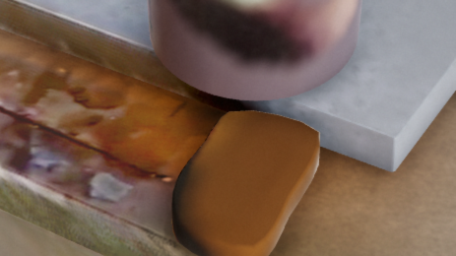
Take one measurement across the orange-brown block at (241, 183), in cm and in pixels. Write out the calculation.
True span ≈ 4.0 cm
Endpoints: (192, 156), (292, 212)
Span in the image = √((292 - 192)² + (212 - 156)²) = 115 px
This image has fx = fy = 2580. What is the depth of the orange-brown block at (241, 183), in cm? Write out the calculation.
Distance = focal length · true span / span in the image = 2580 · 4.0 / 115 = 89.7 cm
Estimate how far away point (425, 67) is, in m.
0.912
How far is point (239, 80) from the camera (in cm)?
89.4
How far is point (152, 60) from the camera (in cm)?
92.5
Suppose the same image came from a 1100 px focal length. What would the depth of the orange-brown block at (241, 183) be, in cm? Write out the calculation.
Distance = focal length · true span / span in the image = 1100 · 4.0 / 115 = 38.3 cm
